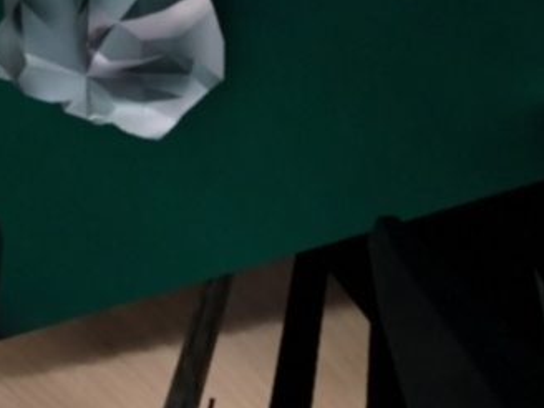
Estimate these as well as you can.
Between the spot at x=422, y=52 and the spot at x=471, y=281, the more distant from the lens is the spot at x=471, y=281.
From the look of it, the crumpled paper at x=170, y=60 is 0.199 m from the camera.
The picture puts the spot at x=151, y=123 at a depth of 0.211 m.
Of the two, the spot at x=121, y=72 and the spot at x=476, y=229, the farther is the spot at x=476, y=229.
The depth of the spot at x=174, y=15 is 0.190 m.
The camera's distance to the spot at x=60, y=292 comes out to 0.350 m.
The distance from the spot at x=174, y=15 to the crumpled paper at x=170, y=60 is 0.015 m.
